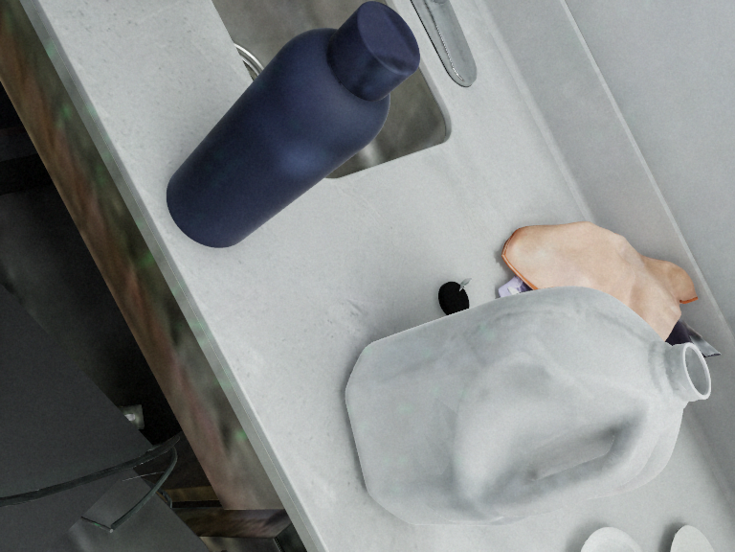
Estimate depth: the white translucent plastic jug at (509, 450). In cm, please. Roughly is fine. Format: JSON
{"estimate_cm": 37}
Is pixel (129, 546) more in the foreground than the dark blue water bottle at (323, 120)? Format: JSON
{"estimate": false}
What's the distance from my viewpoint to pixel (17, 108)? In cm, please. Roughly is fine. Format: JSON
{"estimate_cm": 58}
